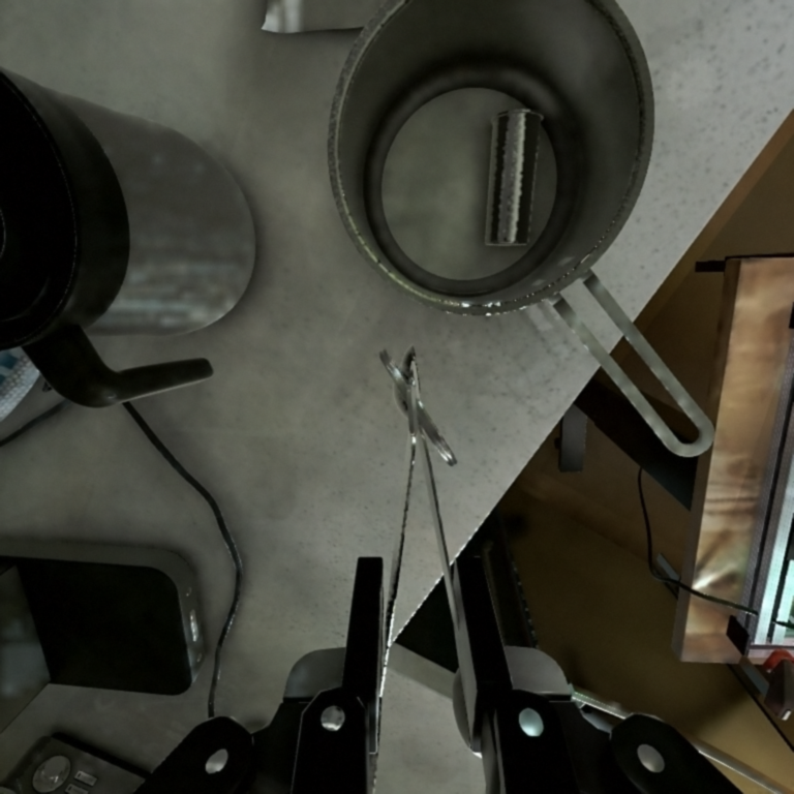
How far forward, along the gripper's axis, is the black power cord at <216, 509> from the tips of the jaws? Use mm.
241 mm forward.
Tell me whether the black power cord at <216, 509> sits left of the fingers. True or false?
true
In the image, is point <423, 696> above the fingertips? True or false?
False.
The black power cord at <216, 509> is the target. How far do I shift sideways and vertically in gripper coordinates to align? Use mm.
Shift 183 mm left and 149 mm down.
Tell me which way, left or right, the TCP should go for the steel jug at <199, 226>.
From what I can see, left.
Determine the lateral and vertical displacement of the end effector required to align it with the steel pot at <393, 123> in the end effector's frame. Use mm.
It's 9 mm left and 177 mm up.
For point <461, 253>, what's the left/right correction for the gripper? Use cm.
Something like 4.6 cm right.
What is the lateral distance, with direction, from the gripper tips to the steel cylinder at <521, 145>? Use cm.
About 7.7 cm right.
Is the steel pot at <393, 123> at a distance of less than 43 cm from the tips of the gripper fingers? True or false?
true
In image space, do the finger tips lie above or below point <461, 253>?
In the frame, the finger tips are below point <461, 253>.
